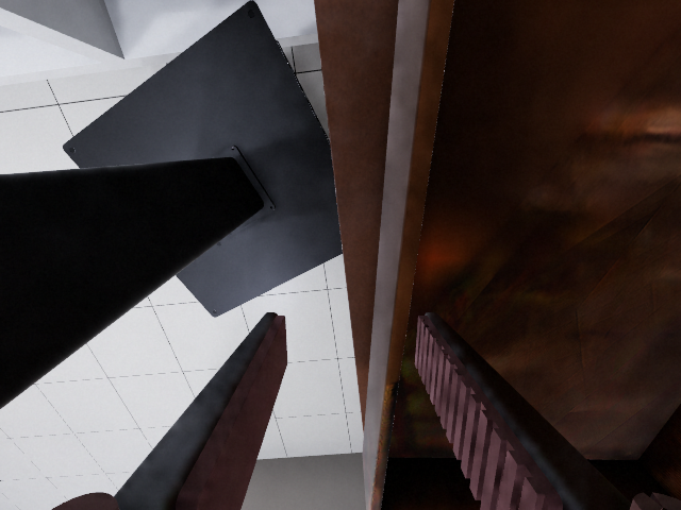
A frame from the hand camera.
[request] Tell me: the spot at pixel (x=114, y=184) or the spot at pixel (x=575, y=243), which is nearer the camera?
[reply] the spot at pixel (x=575, y=243)
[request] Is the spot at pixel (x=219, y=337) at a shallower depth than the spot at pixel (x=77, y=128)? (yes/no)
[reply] no
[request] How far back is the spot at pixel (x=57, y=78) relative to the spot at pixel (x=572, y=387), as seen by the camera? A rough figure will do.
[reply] 56 cm
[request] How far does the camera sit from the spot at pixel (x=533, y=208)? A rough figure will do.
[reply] 19 cm
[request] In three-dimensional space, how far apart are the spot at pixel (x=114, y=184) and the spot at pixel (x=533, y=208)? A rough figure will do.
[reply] 40 cm
